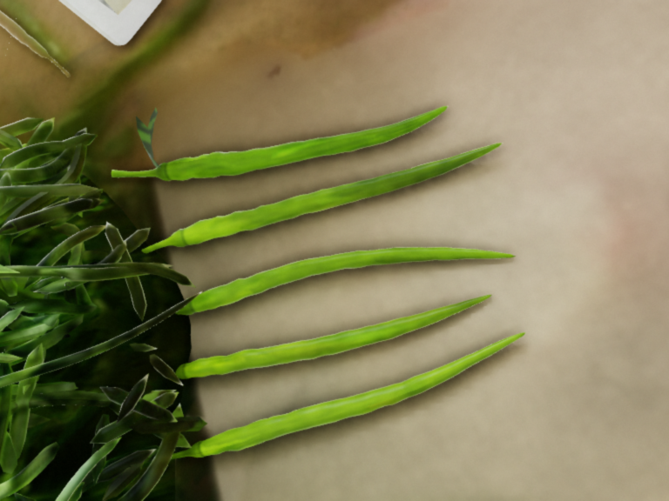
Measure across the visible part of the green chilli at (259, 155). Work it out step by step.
True size ≈ 23.7 cm
Endpoints: (153, 176), (425, 124)
Size in pixels = sqrt((425 - 153)^2 + (176 - 124)^2) = 277 px
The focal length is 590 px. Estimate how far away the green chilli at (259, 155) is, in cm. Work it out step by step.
Distance from the camera = focal length * true size / size in pixels = 590 * 23.7 / 277 = 50.5 cm
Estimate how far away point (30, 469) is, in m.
0.393
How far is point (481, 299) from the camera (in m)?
0.440
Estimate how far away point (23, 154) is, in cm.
50.4
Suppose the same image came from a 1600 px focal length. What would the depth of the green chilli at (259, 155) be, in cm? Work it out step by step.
Distance from the camera = focal length * true size / size in pixels = 1600 * 23.7 / 277 = 136.9 cm
